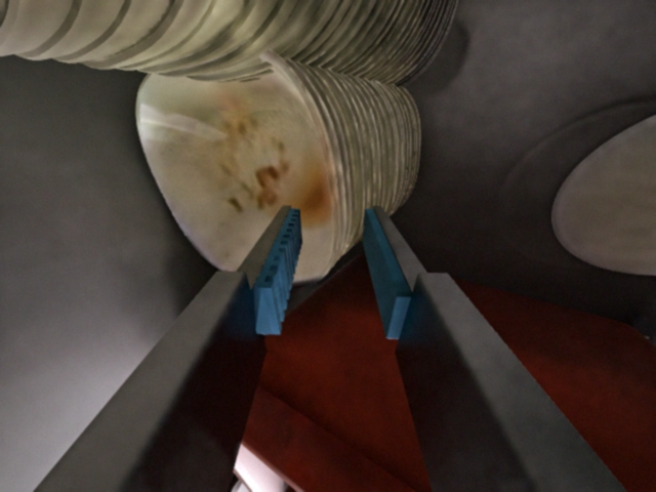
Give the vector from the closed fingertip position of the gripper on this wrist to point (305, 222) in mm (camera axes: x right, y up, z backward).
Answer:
(-19, 9, -76)

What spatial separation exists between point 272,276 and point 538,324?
29.2cm

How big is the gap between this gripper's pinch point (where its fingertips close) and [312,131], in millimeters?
71

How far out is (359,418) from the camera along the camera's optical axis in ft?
0.401

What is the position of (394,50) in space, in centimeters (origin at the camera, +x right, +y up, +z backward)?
(3.6, 10.8, -11.3)

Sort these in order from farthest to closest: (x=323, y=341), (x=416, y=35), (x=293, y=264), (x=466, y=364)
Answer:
1. (x=323, y=341)
2. (x=416, y=35)
3. (x=293, y=264)
4. (x=466, y=364)

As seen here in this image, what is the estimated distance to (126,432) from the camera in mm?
19

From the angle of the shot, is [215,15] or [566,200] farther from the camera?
[566,200]

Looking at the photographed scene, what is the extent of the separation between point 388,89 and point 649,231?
0.267 m

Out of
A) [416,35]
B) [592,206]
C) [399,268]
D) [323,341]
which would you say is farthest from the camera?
[592,206]

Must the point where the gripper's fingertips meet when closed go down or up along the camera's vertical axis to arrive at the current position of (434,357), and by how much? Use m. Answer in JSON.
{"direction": "down", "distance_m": 0.027}

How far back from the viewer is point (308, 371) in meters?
0.146

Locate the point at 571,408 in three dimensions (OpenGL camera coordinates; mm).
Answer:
(164, -109, -138)

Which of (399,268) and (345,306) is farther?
(345,306)

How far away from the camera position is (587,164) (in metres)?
0.183

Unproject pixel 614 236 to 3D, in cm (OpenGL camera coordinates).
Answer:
(27.4, 0.9, -19.6)

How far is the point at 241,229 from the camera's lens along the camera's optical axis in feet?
0.601

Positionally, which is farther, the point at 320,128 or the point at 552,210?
the point at 552,210

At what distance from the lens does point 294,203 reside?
16.8 centimetres

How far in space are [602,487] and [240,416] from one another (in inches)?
1.80

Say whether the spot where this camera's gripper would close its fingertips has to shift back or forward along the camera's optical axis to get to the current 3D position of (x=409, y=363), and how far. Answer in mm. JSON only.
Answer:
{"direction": "back", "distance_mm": 45}

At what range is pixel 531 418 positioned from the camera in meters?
0.020

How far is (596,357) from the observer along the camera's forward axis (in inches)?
7.04

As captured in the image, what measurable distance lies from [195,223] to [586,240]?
0.371m

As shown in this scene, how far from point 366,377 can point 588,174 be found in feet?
0.868

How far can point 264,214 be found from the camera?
183 millimetres
